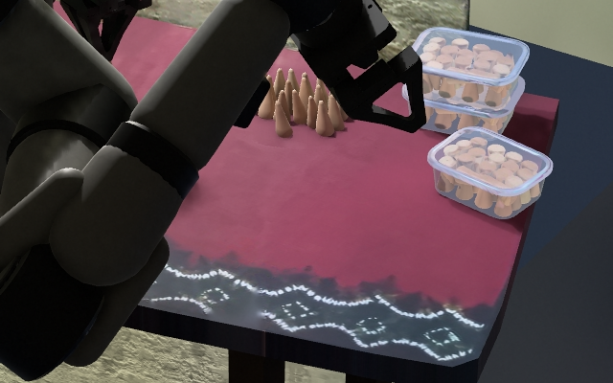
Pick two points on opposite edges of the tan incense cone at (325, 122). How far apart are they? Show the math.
Physical size ≈ 3.2 cm
Endpoints: (325, 106), (325, 136)
Apparent size = 136 − 106 = 30 px
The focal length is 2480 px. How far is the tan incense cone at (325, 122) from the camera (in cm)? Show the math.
Distance = focal length × physical size / apparent size = 2480 × 3.2 / 30 = 264.5 cm
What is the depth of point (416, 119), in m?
1.864
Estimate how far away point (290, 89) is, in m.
2.606
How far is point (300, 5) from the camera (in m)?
1.677
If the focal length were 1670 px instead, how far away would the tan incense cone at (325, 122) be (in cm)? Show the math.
Distance = focal length × physical size / apparent size = 1670 × 3.2 / 30 = 178.1 cm
